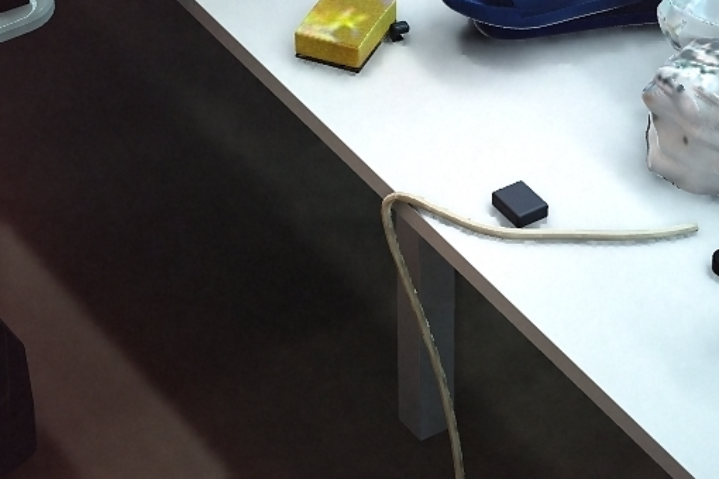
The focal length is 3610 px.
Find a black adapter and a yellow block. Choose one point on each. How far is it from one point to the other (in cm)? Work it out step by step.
Black adapter: at (505, 199), depth ≈ 350.9 cm
Yellow block: at (344, 17), depth ≈ 371.4 cm
Offset in the image plane ≈ 24.9 cm
Depth offset = 371.4 − 350.9 = 20.5 cm
Distance = √(offset in the image plane² + depth offset²) = √(24.9² + 20.5²) = 32.3 cm
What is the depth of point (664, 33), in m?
3.621
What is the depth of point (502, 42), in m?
3.739
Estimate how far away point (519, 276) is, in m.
3.444
